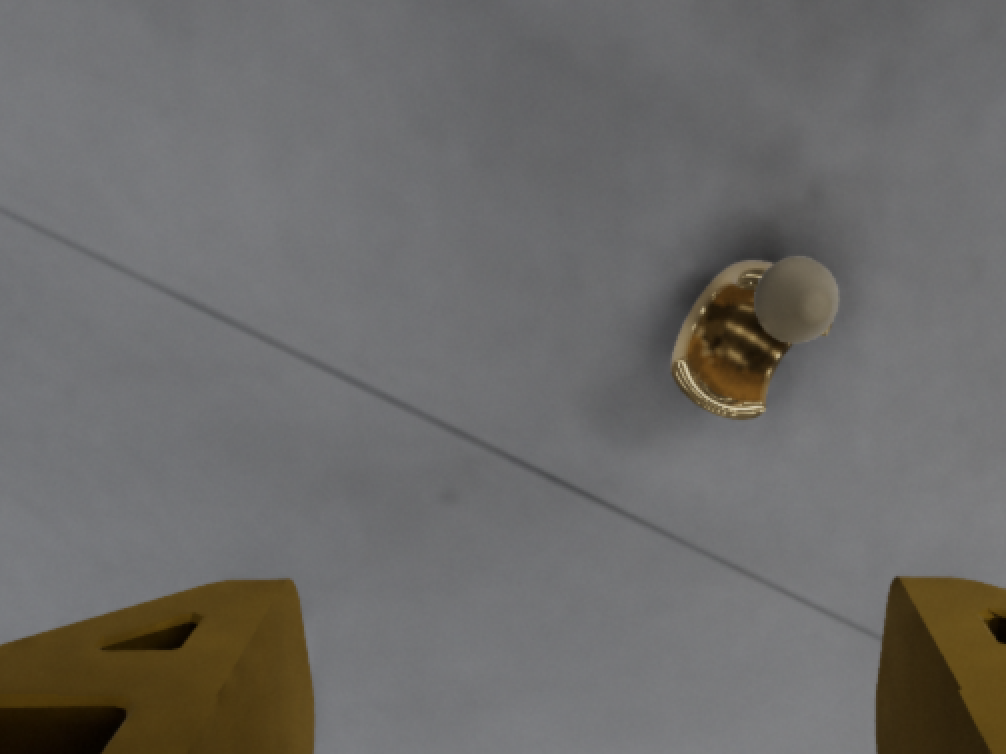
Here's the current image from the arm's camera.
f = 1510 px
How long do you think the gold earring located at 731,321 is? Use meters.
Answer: around 0.015 m
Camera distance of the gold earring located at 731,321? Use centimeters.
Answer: around 12.6 cm
